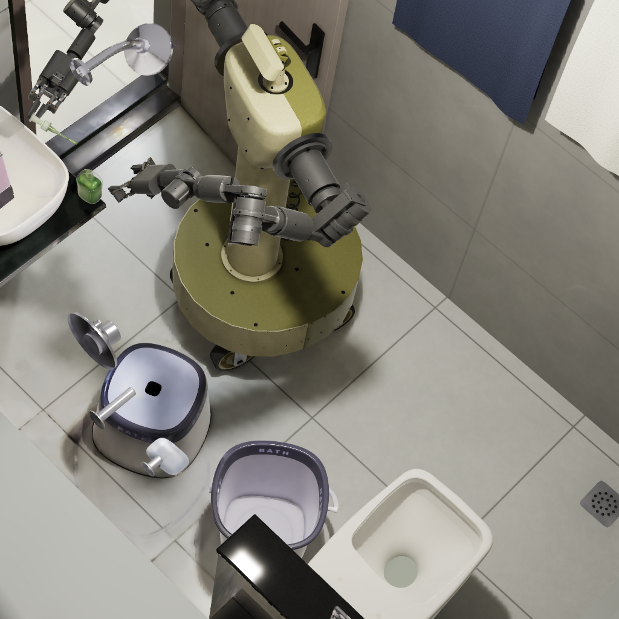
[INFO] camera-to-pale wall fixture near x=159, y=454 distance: 395 cm
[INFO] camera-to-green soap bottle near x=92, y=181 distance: 410 cm
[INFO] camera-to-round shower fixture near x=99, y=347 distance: 357 cm
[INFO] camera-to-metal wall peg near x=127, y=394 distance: 398 cm
